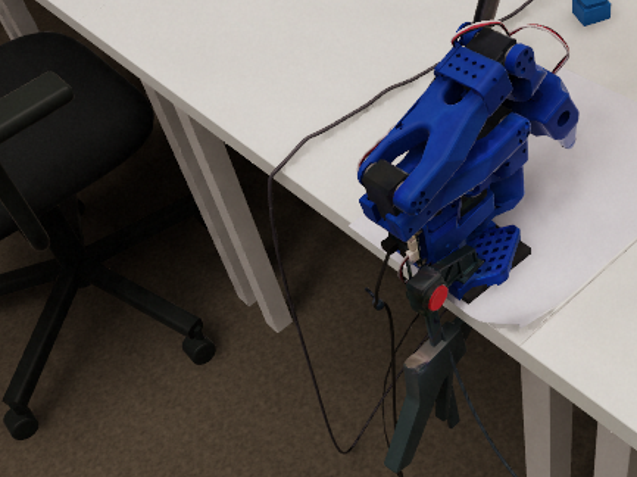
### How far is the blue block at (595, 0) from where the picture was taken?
943 mm.

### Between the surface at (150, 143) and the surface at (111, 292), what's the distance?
approx 594 mm

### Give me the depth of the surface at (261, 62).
The depth is 1036 mm.

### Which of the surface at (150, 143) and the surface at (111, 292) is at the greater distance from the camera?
The surface at (150, 143), I'd say.

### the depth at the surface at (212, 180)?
Approximately 1400 mm.

